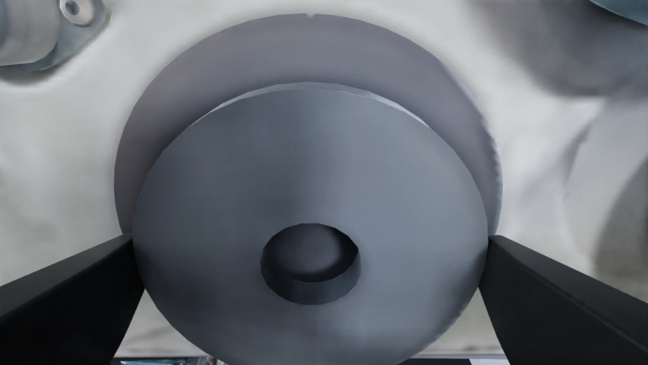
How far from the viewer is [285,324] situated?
7.9cm

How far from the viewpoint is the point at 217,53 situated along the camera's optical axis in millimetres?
71

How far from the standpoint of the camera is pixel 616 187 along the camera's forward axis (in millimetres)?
97

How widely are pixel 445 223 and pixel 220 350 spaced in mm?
61

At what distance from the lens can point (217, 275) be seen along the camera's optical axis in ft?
0.239

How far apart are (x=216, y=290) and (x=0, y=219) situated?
7.7 cm

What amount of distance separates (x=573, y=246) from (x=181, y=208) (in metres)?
0.114

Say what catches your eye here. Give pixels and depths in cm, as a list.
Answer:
- grey metal ring [236,207]: 6.6 cm

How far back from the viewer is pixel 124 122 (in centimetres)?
8.8

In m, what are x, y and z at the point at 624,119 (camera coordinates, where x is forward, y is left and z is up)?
(0.089, -0.079, 0.016)

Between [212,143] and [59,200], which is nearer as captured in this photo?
[212,143]

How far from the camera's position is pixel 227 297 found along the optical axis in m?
0.076

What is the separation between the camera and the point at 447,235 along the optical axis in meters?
0.069

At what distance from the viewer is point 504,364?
3.775 ft

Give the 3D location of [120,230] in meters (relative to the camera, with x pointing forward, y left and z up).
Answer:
(0.101, 0.061, -0.015)

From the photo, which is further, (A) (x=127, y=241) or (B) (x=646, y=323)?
(A) (x=127, y=241)

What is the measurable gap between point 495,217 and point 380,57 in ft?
0.168

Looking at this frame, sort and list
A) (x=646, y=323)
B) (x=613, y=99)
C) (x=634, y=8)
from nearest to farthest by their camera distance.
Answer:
(x=646, y=323), (x=634, y=8), (x=613, y=99)
